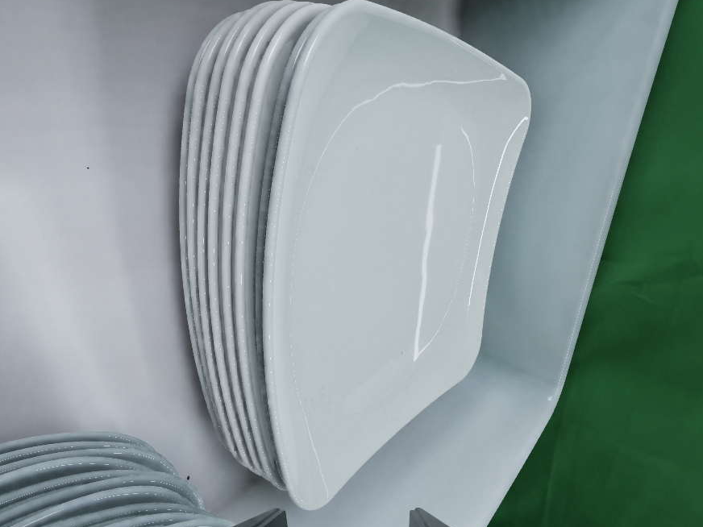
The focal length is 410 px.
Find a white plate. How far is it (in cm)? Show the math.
Location: (392, 107)
Opposite edges: (321, 506), (427, 23)
Span in pixels = √((427 - 321)² + (506 - 23)²) = 494 px
True span ≈ 24.3 cm
Distance from the camera = focal length · true span / span in pixels = 410 · 24.3 / 494 = 20.2 cm
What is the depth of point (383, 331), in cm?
26.1
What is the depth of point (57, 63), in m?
0.145
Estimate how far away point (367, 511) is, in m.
0.291
